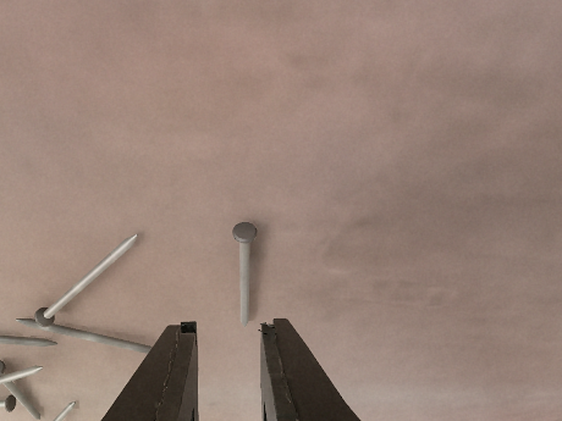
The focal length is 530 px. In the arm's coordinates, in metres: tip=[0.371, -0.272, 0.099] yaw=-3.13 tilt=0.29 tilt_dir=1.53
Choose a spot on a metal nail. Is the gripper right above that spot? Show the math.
Metal nail: at (249, 234)
Spot straight below the gripper: (229, 257)
Offset right in the image ~ 0.004 m
Offset up in the image ~ 0.012 m
Image right, in the arm's axes = (cos(yaw), sin(yaw)) = (cos(-3.13), sin(-3.13)) = (-1.000, -0.012)
Image up, in the arm's axes = (-sin(yaw), cos(yaw)) = (0.012, -1.000)
Move = offset right * image right + offset up * image up = 0.004 * (-1.000, -0.012) + 0.012 * (0.012, -1.000) = (-0.004, -0.012) m
Target = tip + move = (0.371, -0.272) + (-0.004, -0.012) = (0.367, -0.284) m
Distance to move = sqrt((-0.004)**2 + (-0.012)**2) = 0.013 m
Lined up (within 0.02 m)? 0.013 < 0.02, so yes
